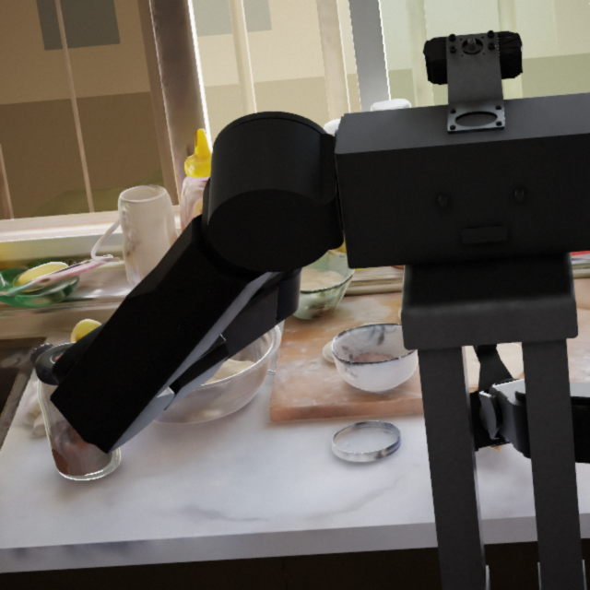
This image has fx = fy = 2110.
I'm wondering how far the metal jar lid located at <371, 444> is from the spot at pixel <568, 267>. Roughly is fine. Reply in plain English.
From the spot at pixel <568, 267> to the metal jar lid located at <371, 444> it is 71 centimeters.
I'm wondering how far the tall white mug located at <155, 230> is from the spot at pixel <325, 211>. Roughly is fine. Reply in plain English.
From the spot at pixel <325, 211> to the tall white mug located at <155, 230> it is 103 centimeters.
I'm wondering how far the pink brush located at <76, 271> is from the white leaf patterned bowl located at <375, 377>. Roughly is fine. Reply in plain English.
From the white leaf patterned bowl located at <375, 377> to the pink brush located at <76, 271> it is 57 centimeters.
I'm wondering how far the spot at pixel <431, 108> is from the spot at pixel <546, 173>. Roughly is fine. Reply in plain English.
From the spot at pixel <546, 173> to the spot at pixel <431, 108> it is 15 centimeters.
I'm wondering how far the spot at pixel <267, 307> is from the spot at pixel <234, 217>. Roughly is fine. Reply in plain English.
From the spot at pixel <234, 217> to the spot at pixel <267, 307> it is 41 centimeters.
